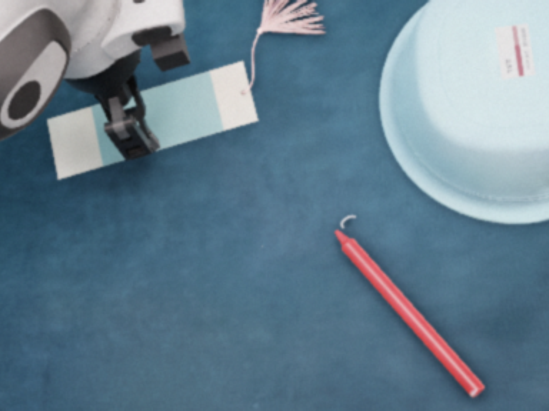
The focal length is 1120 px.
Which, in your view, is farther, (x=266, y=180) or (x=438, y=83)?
(x=266, y=180)

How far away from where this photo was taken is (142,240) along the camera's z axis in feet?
3.51

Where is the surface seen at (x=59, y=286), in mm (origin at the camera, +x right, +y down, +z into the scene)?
(-205, 77, 1072)

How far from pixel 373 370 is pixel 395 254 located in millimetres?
107

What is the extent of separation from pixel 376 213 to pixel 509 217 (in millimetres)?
121

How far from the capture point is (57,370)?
104.8 cm

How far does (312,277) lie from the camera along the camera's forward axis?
1028mm

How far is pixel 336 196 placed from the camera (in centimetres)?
104.7

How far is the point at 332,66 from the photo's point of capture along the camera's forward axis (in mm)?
1086

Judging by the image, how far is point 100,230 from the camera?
1.08 m

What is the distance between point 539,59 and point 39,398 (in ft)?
1.79

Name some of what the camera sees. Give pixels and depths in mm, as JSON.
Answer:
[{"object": "bookmark", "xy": [212, 94], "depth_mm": 1100}, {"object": "red candle", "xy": [402, 310], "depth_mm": 990}]

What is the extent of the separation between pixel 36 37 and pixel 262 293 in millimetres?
357

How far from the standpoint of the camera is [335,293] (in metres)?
1.02

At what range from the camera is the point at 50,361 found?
3.451 ft

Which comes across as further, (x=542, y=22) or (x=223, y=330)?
(x=223, y=330)

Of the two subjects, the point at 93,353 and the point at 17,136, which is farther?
the point at 17,136

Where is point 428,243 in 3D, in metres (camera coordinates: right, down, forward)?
(0.140, 0.035, 1.017)
